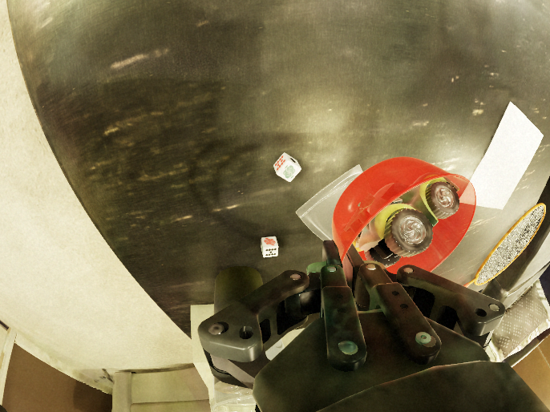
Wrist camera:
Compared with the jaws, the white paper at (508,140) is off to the right.
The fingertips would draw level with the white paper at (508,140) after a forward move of 13.5cm.
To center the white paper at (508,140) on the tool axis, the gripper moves 28.3cm right and 9.6cm up.
